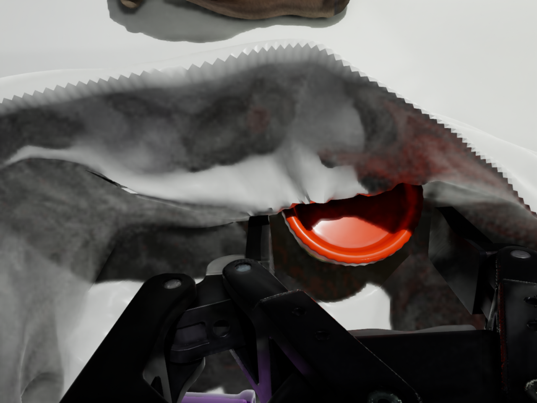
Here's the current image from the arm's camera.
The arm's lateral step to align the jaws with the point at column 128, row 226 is nine centimetres left.
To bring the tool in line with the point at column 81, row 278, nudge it left.
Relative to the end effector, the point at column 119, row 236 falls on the left.
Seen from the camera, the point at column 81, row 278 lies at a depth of nineteen centimetres.
